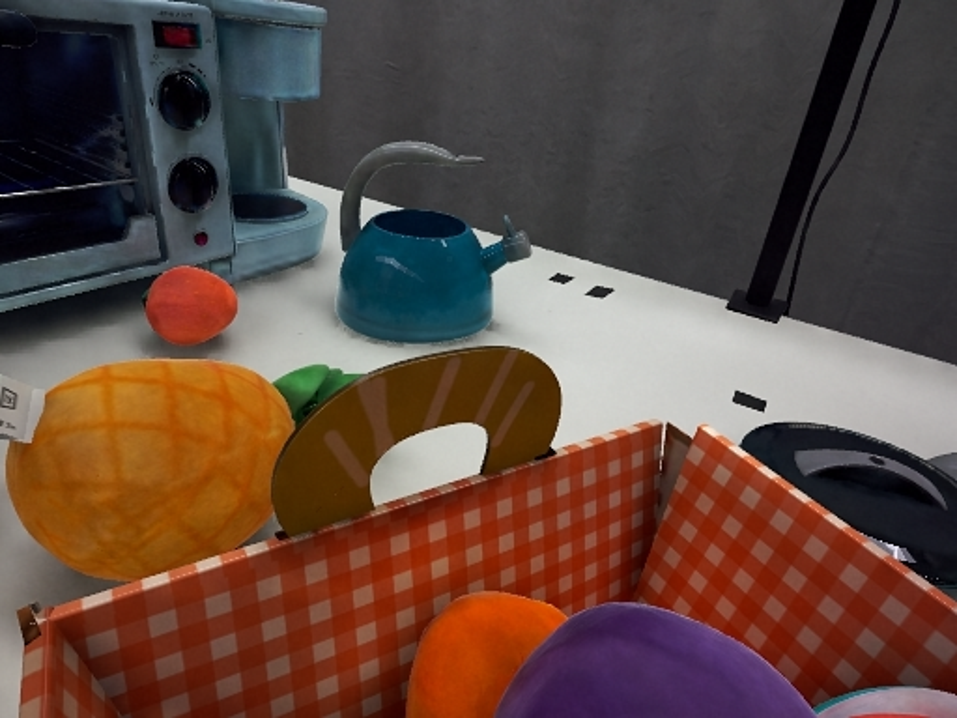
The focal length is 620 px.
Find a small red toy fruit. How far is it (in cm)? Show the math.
Pixel: (191, 292)
Edges: (159, 275), (218, 334)
Size in pixels = √((218 - 159)² + (334 - 275)²) = 83 px
Real size ≈ 5.2 cm
Depth = focal length × real size / size in pixels = 620 × 5.2 / 83 = 38.8 cm
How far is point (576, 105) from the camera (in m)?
1.008
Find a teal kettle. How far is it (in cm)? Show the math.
Pixel: (427, 273)
Edges: (340, 238), (530, 249)
Size in pixels = √((530 - 340)² + (249 - 238)²) = 190 px
Real size ≈ 14.3 cm
Depth = focal length × real size / size in pixels = 620 × 14.3 / 190 = 46.7 cm
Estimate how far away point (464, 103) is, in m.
1.064
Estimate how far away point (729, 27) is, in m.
0.852
